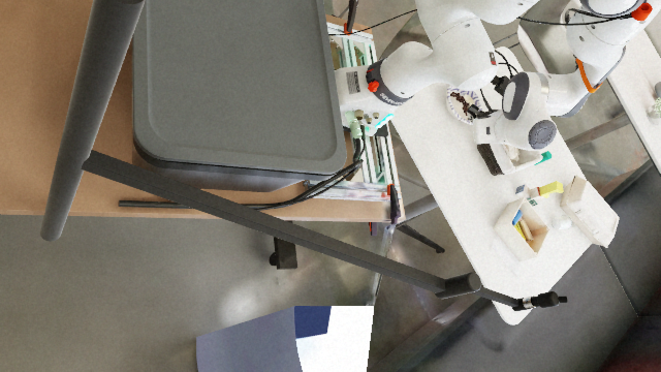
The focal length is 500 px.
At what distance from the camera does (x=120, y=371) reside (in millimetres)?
1485

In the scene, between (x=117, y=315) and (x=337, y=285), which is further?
(x=337, y=285)

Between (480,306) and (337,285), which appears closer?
(480,306)

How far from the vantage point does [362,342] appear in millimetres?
1202

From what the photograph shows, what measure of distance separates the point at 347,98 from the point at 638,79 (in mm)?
1908

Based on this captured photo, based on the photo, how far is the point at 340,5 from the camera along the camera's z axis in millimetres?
2579

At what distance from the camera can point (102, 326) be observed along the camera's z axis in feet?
4.925

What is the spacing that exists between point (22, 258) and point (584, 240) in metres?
1.778

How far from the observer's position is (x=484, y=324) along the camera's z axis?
66.83 inches

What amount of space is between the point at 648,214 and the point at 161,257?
237.7cm

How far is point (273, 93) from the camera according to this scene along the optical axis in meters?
0.962

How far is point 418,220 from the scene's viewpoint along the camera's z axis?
2359 mm

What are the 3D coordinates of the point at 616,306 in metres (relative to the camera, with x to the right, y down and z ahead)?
(1.220, 0.514, 2.143)

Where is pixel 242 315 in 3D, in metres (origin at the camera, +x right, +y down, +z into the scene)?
(-0.307, 0.450, 1.743)

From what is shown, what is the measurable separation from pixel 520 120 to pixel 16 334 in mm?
1433

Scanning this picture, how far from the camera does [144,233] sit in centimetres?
165.9

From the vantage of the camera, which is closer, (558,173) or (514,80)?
(514,80)
